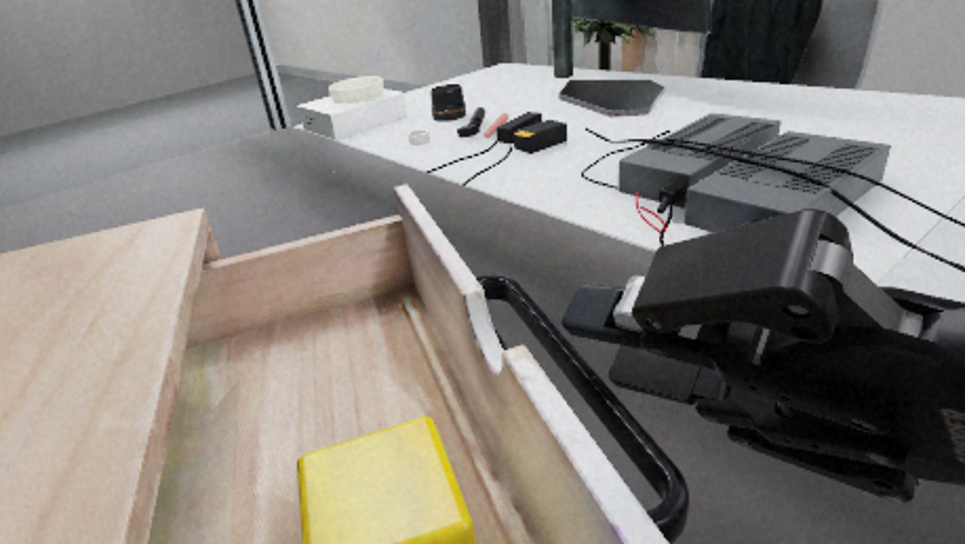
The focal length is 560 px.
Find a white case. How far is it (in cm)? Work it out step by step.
Pixel: (342, 108)
Edges: (301, 122), (398, 92)
Span in the image = sqrt((398 - 301)**2 + (122 - 92)**2) = 102 px
Real span ~ 23.8 cm
Depth = focal length * real span / span in the image = 560 * 23.8 / 102 = 130.7 cm
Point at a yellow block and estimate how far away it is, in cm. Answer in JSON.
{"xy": [386, 490], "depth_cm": 17.7}
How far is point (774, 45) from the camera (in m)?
1.545
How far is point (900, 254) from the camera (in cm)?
55.4
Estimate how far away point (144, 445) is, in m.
0.168
